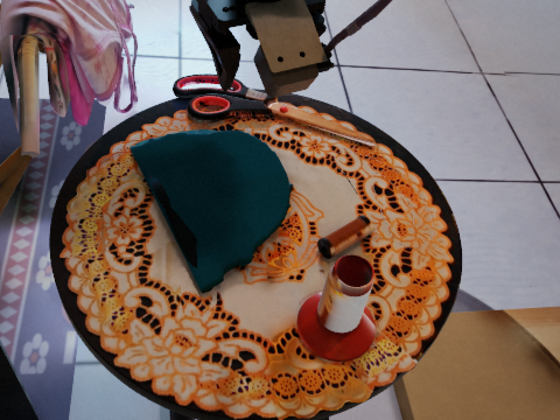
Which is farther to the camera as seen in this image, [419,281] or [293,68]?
[419,281]

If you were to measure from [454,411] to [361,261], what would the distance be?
0.78 metres

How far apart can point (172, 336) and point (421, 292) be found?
24.8 centimetres

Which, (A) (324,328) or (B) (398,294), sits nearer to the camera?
(A) (324,328)

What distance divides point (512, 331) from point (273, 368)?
2.975 ft

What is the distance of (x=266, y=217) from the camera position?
0.65m

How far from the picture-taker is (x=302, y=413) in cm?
53.4

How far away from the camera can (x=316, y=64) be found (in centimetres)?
52.5

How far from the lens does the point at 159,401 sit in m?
0.54

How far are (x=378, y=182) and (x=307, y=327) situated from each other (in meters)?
0.21

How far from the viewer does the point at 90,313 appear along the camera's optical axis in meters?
0.57

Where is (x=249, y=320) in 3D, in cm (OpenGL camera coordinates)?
(-2.9, -10.3, -58.6)

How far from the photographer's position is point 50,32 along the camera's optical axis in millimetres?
816

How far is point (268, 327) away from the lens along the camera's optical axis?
584 millimetres

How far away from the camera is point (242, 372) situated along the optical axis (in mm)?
554

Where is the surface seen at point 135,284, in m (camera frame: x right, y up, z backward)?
(-0.138, -0.071, -0.599)

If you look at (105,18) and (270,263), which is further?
(105,18)
